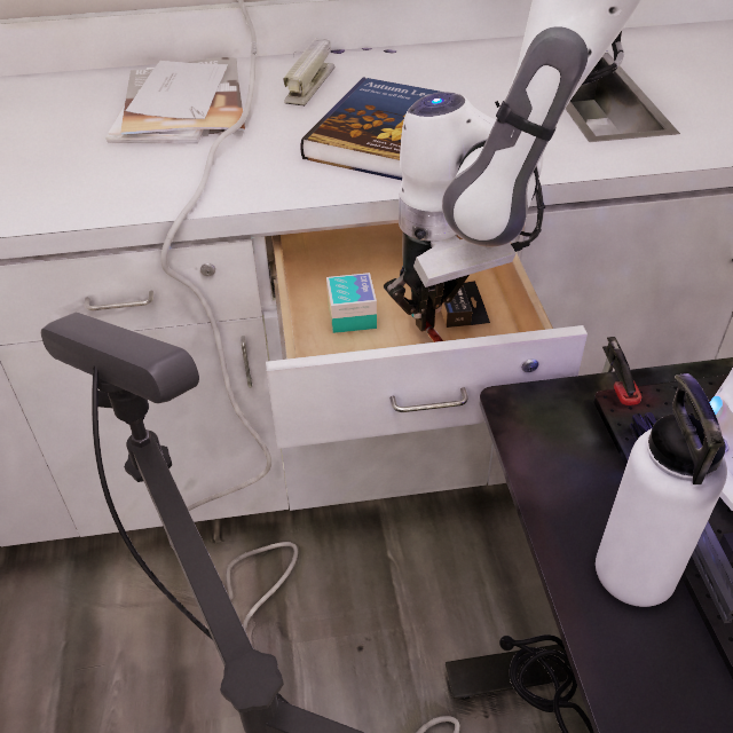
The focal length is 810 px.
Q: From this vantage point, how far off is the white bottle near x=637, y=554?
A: About 0.82 m.
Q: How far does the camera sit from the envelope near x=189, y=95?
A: Roughly 1.47 m.
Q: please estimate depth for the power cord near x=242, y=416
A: 1.47 m, roughly.
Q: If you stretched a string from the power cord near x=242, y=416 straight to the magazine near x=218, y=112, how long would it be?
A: I get 0.54 m.
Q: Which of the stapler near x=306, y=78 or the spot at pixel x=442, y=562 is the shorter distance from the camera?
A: The stapler near x=306, y=78 is nearer.
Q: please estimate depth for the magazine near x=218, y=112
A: Maybe 1.43 m.
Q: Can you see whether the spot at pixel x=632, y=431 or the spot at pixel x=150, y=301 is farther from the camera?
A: My answer is the spot at pixel x=150, y=301.
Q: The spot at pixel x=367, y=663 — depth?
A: Around 1.62 m.
